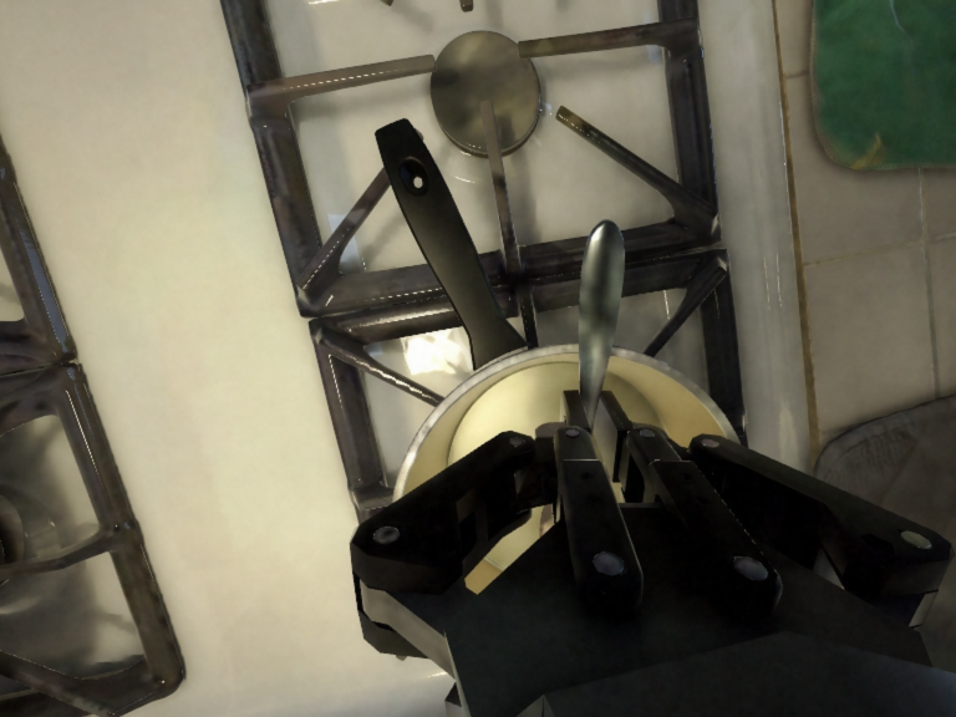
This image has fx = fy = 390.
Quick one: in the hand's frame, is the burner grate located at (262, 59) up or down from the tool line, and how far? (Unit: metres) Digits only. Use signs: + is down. -0.166
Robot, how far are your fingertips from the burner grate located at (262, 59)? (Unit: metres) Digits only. 0.261
